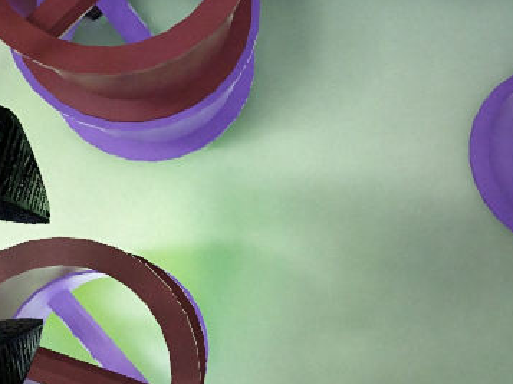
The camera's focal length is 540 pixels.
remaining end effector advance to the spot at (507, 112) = 0.159 m
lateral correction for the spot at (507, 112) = Right by 0.222 m
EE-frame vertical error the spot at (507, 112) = Up by 0.097 m
